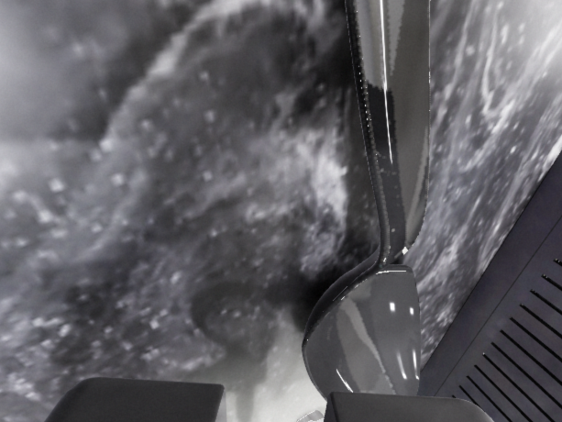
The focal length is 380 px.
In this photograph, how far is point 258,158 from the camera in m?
0.10

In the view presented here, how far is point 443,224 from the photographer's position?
16.7 cm

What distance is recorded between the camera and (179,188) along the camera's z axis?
9.4cm

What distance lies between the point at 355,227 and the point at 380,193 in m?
0.04

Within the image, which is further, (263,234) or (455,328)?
(455,328)

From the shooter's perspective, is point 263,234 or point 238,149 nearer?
point 238,149

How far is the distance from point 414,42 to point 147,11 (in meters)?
0.06

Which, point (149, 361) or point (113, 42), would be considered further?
point (149, 361)

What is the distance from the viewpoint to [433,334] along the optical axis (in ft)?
0.77

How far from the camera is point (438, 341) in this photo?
248 millimetres

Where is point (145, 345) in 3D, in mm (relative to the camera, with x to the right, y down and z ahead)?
(-43, 42, 117)

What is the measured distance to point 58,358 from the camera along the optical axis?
0.10 meters

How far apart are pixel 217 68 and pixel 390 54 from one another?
0.04 metres

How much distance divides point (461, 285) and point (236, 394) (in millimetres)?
135

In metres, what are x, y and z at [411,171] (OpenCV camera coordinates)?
(0.033, -0.010, 0.099)

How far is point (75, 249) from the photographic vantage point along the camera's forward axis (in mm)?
88

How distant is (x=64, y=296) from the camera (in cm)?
9.4
